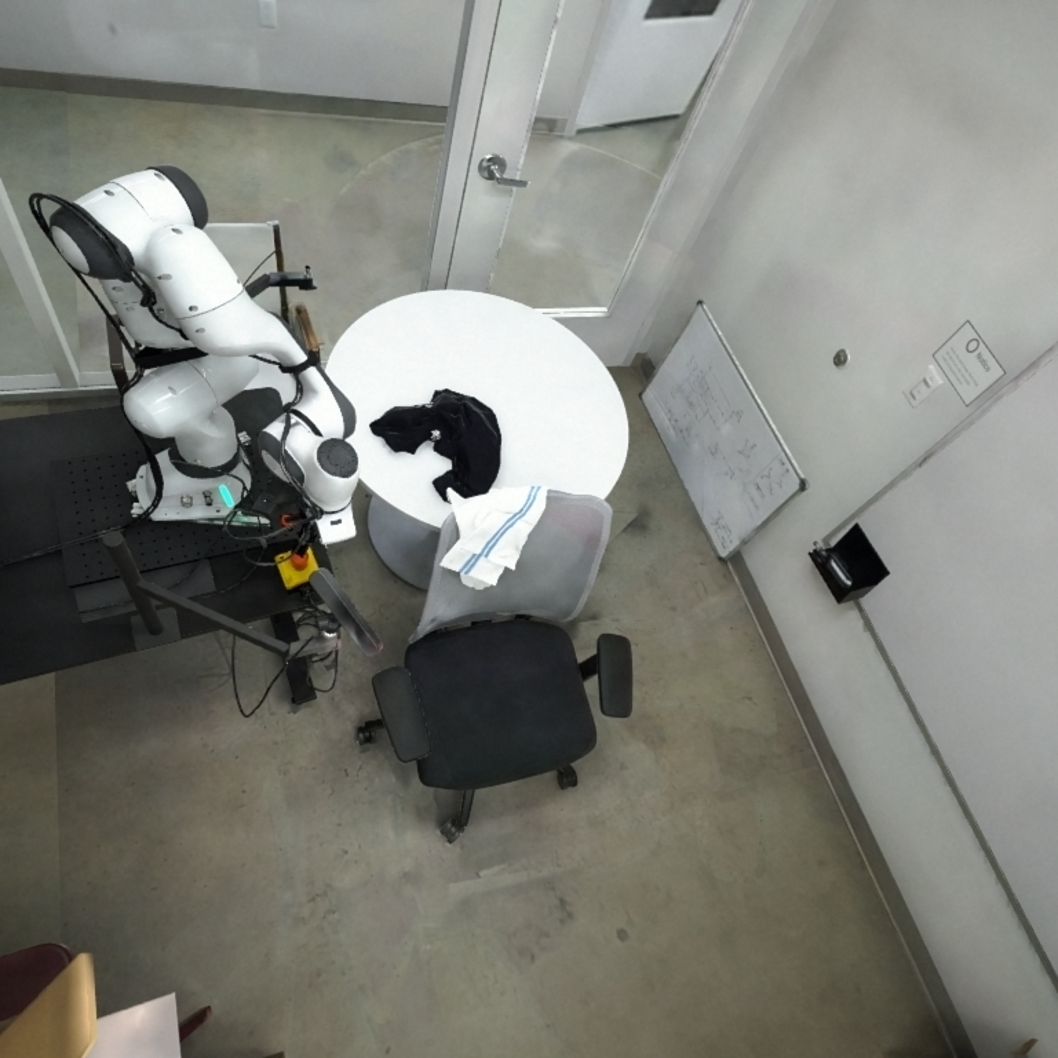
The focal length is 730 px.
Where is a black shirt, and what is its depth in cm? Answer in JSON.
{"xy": [470, 423], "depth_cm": 198.9}
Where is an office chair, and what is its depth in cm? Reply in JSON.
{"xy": [535, 700], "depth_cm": 205.7}
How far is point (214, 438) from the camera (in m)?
1.402
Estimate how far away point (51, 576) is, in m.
1.453
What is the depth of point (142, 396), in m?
1.243
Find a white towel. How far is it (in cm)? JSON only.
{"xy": [511, 513], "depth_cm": 166.1}
